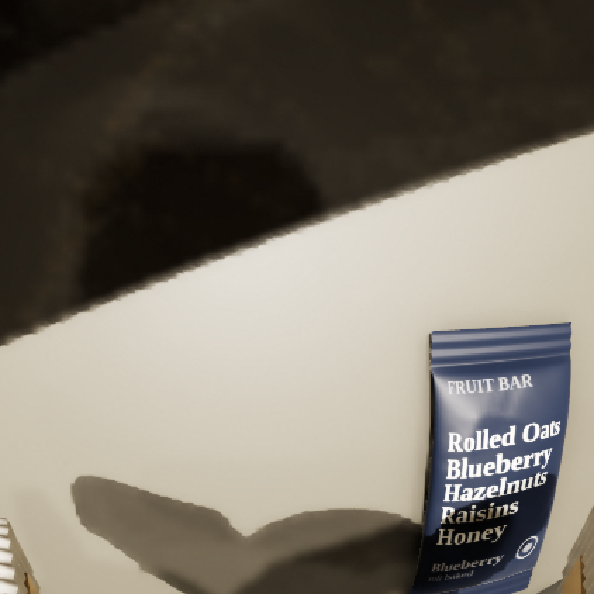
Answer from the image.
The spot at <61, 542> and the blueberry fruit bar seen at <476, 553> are 17.0 cm apart.
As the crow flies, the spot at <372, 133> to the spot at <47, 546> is 21.9 cm.
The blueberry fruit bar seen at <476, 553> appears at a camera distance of 12.8 cm.
